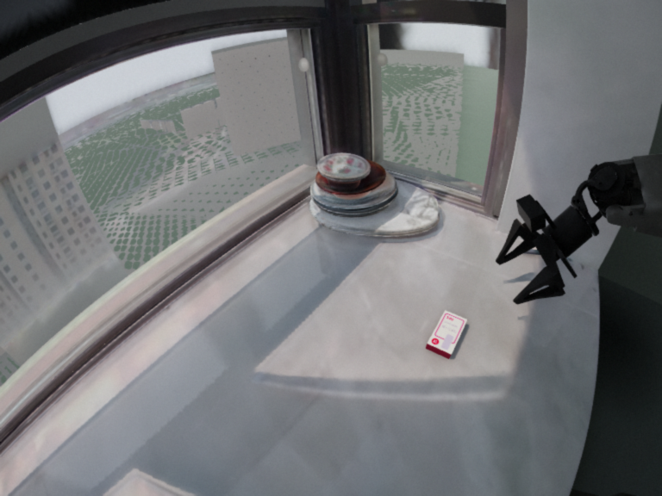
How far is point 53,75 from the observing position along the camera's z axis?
20.1 cm

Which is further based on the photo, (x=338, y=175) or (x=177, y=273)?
(x=338, y=175)

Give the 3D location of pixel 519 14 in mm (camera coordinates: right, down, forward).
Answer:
(332, -413, 316)

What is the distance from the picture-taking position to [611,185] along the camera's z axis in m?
0.247

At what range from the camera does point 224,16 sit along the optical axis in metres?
0.356

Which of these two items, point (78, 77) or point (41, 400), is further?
point (41, 400)

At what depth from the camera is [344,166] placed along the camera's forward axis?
0.637m

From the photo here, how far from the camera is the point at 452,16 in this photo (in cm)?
39.9

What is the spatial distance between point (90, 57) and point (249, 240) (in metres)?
0.467

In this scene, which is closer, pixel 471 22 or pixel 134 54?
pixel 134 54

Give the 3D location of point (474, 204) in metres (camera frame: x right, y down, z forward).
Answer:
(0.341, -0.103, 0.629)

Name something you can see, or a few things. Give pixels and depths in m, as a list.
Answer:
- staple box (438, 345): 0.364 m
- small patterned dish (337, 164): 0.642 m

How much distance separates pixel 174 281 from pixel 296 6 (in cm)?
61.0

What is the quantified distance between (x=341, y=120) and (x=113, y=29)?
1.864ft

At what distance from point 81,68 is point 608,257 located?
7.404ft

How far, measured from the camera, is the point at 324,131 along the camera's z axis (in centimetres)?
70.1

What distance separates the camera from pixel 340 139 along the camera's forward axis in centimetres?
72.6

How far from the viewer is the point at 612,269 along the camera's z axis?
120.0cm
